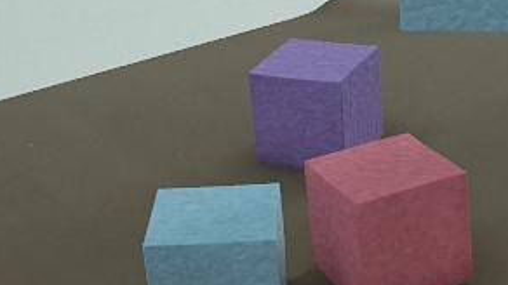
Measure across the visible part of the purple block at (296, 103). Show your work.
Real span ≈ 8.4 cm
Opposite edges: (252, 106), (380, 99)
Apparent span = sqrt((380 - 252)^2 + (106 - 99)^2) = 128 px
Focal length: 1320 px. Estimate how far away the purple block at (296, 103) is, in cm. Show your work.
Distance = focal length * real span / apparent span = 1320 * 8.4 / 128 = 86.6 cm
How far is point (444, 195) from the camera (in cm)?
65.2
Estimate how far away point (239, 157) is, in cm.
83.7
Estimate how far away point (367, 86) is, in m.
0.82
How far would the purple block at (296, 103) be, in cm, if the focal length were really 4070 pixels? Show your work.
Distance = focal length * real span / apparent span = 4070 * 8.4 / 128 = 267.1 cm
